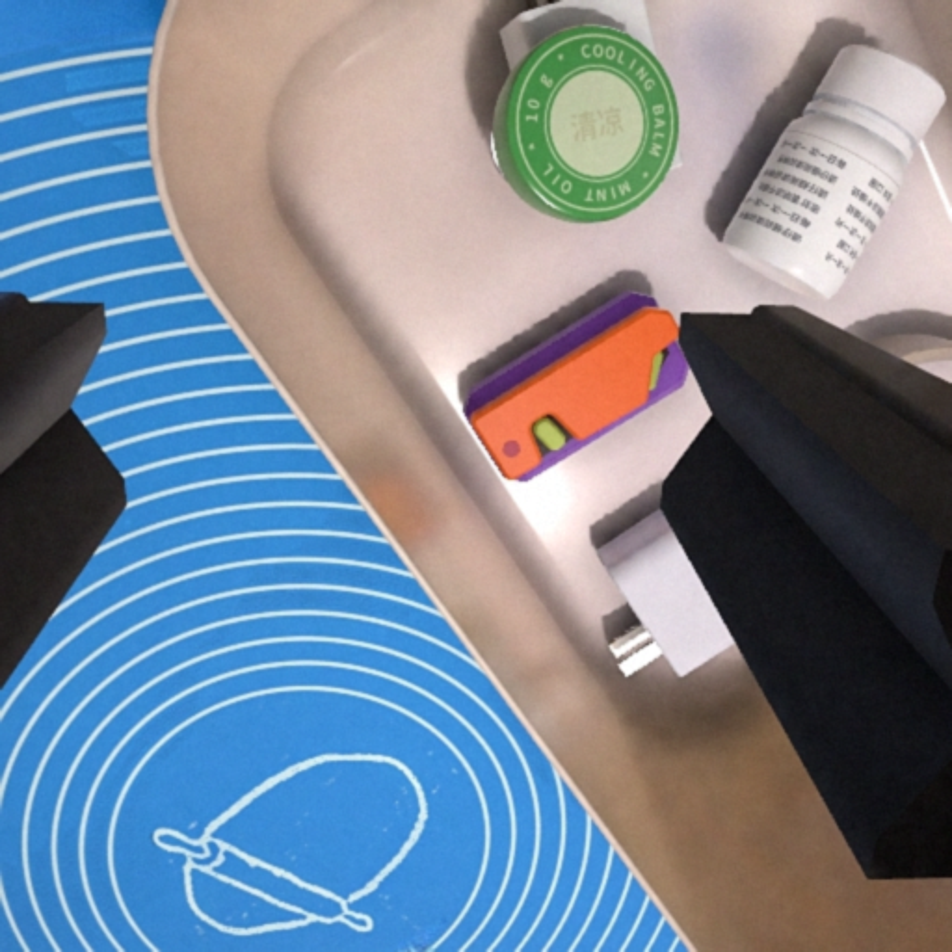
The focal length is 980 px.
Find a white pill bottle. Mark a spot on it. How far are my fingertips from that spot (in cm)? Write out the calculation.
Where the fingertips would meet: at (398, 396), depth: about 10.6 cm
White pill bottle: at (796, 212), depth: about 26.4 cm
Forward = object depth - fingertip depth = 26.4 - 10.6 = 15.8 cm
Right of the fingertips: about 9.5 cm
Down from the fingertips: about -6.2 cm
Straight-line distance = sqrt(forward^2 + right^2 + down^2) = sqrt(15.8^2 + 9.5^2 + (-6.2)^2) = 19.5 cm
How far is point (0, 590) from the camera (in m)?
0.075
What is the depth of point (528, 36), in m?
0.248
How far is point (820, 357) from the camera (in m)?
0.083
